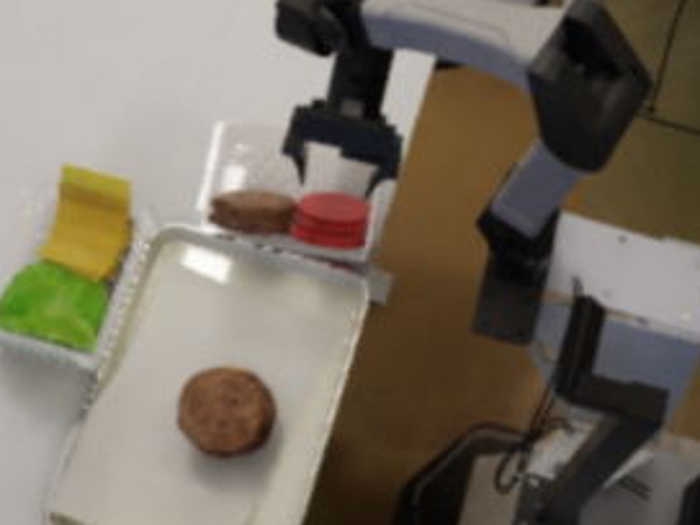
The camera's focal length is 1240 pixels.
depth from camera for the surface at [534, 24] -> Roughly 3.4 feet.
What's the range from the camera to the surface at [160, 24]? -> Roughly 5.0 feet.
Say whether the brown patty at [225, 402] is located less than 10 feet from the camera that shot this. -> Yes.
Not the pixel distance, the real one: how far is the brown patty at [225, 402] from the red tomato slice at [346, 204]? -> Roughly 0.9 feet.
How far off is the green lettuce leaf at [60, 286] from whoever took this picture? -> Roughly 4.4 feet.
